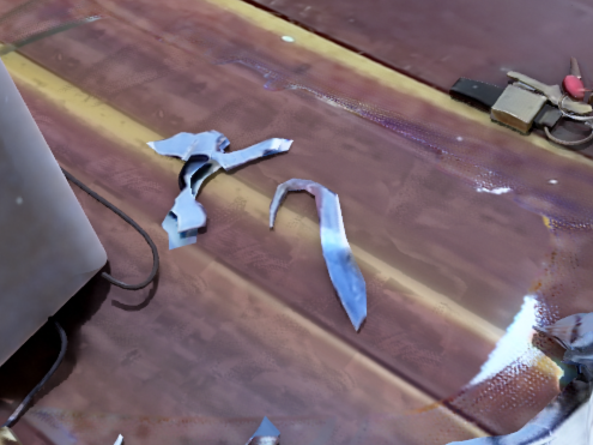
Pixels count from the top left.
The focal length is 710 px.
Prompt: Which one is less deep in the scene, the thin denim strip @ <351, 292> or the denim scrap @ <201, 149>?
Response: the thin denim strip

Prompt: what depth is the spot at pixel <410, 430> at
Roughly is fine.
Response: roughly 39 centimetres

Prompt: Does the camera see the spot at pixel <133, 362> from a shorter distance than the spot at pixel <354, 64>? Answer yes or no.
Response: yes

